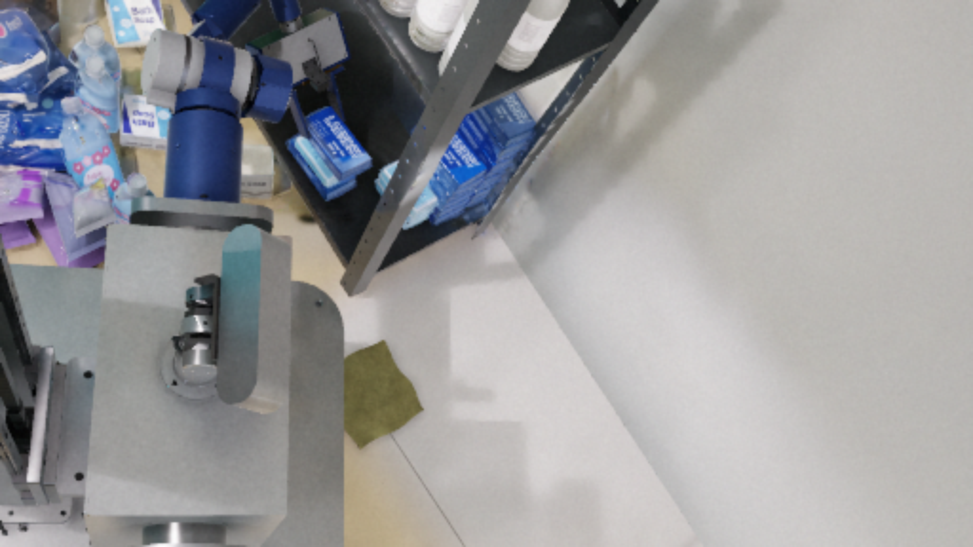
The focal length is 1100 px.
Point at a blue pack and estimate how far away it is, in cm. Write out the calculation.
Location: (329, 132)
Endpoints: (311, 112), (358, 174)
Size in pixels = sqrt((358 - 311)**2 + (174 - 112)**2) = 78 px
Real size ~ 13.2 cm
Distance = focal length * real size / size in pixels = 1100 * 13.2 / 78 = 186.2 cm
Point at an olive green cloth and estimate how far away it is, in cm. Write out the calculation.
Location: (379, 388)
Endpoints: (350, 353), (392, 433)
Size in pixels = sqrt((392 - 350)**2 + (433 - 353)**2) = 90 px
Real size ~ 15.7 cm
Distance = focal length * real size / size in pixels = 1100 * 15.7 / 90 = 191.9 cm
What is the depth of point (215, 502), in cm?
100.9
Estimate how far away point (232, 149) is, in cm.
119.9
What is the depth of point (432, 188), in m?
1.913
